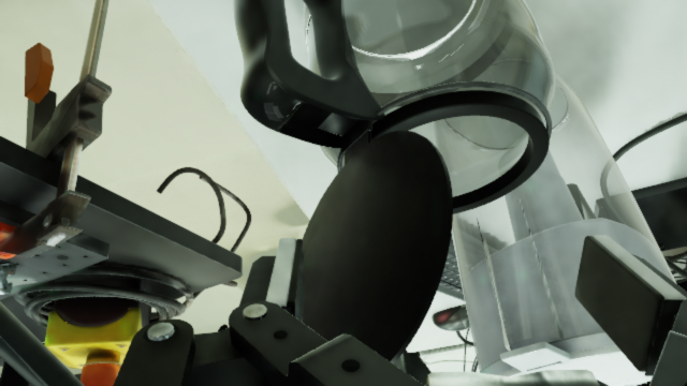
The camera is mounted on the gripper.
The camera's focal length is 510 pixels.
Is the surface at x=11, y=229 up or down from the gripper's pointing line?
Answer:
down
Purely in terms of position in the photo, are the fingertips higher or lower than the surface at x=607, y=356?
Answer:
higher
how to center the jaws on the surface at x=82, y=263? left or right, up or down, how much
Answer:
9.9 in left; 5.2 in down
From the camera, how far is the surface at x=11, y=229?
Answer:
14.7 in
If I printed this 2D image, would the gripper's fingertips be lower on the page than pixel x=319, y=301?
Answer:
no
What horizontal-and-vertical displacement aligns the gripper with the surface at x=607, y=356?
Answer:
5.1 in right; 4.8 in down
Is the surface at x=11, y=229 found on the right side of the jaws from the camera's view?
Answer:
no
